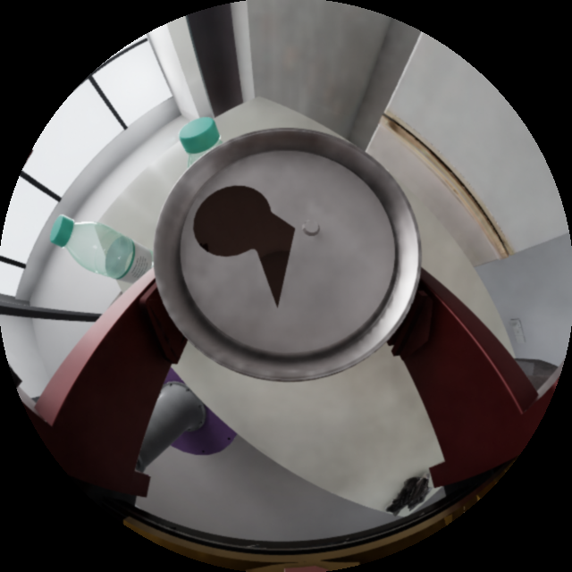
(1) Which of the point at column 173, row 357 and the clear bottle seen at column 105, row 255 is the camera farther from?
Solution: It's the clear bottle seen at column 105, row 255.
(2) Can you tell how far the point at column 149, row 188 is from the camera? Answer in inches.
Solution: It's roughly 13.7 inches from the lens.
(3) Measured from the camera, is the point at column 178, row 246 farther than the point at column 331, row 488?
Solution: No.
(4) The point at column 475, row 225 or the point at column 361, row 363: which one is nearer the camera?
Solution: The point at column 361, row 363 is closer.
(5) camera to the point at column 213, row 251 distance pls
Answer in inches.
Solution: That's 3.0 inches.
